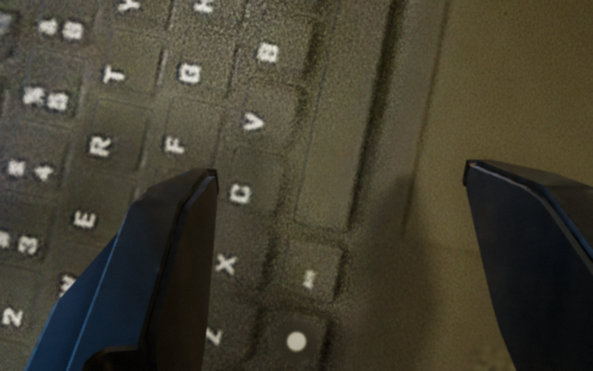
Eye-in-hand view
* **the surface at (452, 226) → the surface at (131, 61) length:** 9 cm.
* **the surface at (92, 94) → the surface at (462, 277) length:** 10 cm.
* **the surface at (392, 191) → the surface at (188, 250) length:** 7 cm.
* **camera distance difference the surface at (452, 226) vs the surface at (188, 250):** 6 cm.
